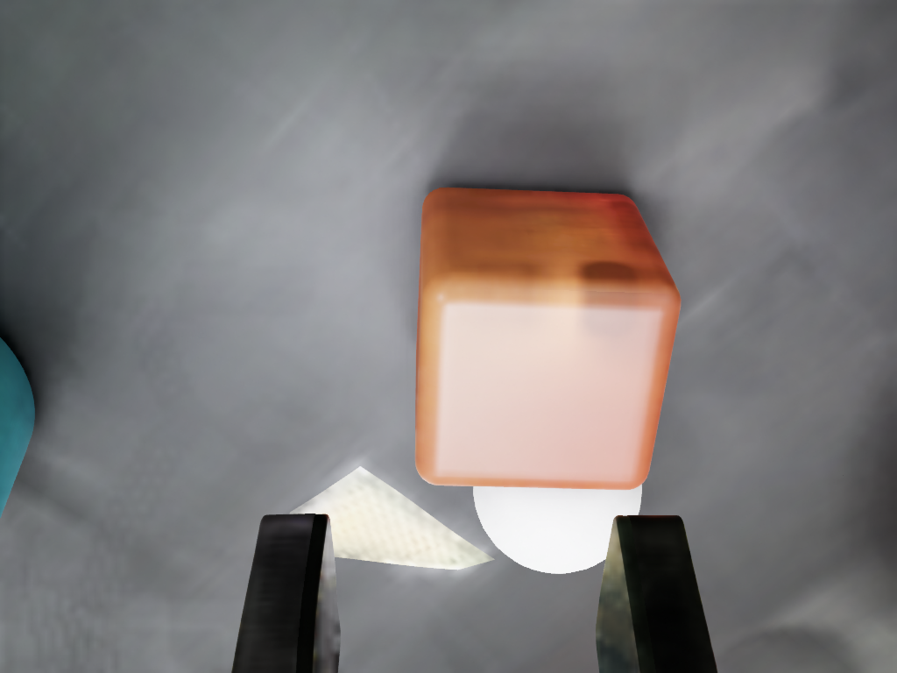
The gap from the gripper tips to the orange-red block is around 0.08 m.
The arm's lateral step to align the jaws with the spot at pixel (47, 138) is 0.09 m to the left.
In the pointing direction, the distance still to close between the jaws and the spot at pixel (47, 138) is 0.13 m.
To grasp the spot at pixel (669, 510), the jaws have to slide right.
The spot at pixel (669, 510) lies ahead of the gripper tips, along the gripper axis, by 0.11 m.
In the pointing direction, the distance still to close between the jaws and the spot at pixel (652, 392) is 0.07 m.
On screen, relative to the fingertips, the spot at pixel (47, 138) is higher.
